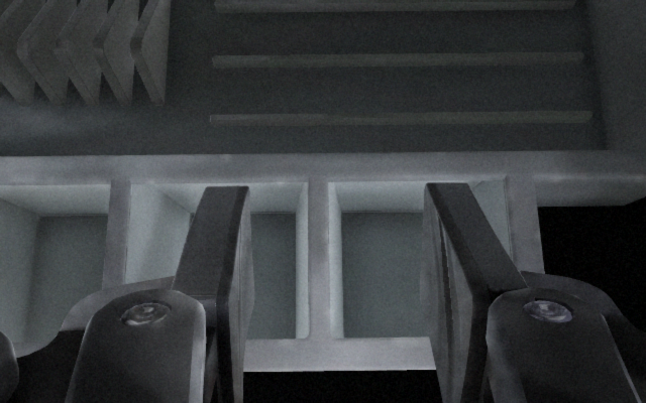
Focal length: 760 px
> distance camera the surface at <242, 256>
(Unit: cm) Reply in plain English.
11.1 centimeters, roughly.
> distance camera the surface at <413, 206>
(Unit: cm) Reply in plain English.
20.6 centimeters, roughly.
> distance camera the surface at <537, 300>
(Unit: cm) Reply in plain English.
7.9 centimeters, roughly.
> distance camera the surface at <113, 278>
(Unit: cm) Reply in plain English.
15.4 centimeters, roughly.
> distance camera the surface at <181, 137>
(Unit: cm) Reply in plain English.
22.2 centimeters, roughly.
